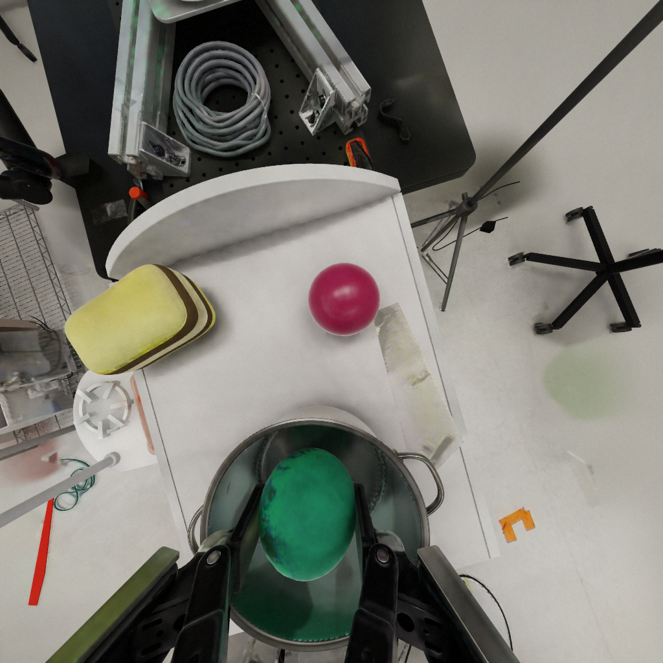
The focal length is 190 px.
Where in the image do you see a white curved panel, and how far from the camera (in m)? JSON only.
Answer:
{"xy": [190, 216], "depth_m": 0.125}

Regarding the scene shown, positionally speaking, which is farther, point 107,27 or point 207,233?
point 107,27

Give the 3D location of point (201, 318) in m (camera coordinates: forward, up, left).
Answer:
(0.133, 0.009, 0.089)

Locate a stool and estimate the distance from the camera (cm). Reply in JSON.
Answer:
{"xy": [605, 274], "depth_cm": 84.3}

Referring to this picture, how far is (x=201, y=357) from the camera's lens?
0.163 metres

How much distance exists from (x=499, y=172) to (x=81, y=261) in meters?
1.882

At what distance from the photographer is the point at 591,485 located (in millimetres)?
957

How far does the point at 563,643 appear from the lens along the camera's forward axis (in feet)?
3.085

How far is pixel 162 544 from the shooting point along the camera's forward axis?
1002 millimetres

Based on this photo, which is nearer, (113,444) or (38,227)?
(113,444)

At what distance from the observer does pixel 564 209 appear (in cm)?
99.6

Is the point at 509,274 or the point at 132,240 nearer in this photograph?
the point at 132,240

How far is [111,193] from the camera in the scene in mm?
300

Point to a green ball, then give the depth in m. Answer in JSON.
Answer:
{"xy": [321, 500], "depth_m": 0.098}

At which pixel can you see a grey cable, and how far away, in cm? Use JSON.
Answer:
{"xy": [215, 76], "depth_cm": 27.9}

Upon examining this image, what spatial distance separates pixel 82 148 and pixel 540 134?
33.97 inches

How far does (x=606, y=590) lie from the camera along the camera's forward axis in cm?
94.2

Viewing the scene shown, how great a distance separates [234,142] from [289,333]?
299 millimetres

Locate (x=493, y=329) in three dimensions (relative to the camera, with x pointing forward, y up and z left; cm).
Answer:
(98.9, 1.2, -82.2)

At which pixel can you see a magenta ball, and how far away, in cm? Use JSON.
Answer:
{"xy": [346, 304], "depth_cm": 11.2}

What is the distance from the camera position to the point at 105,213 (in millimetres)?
297

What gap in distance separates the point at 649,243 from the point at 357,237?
1.818 meters
